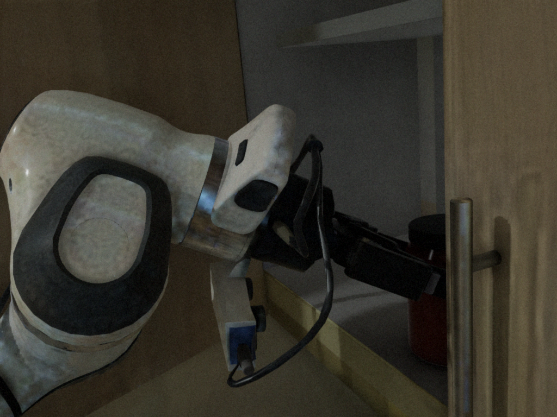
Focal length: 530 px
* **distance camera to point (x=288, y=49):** 0.697 m
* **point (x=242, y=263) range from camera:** 0.413 m
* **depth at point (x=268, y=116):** 0.365 m
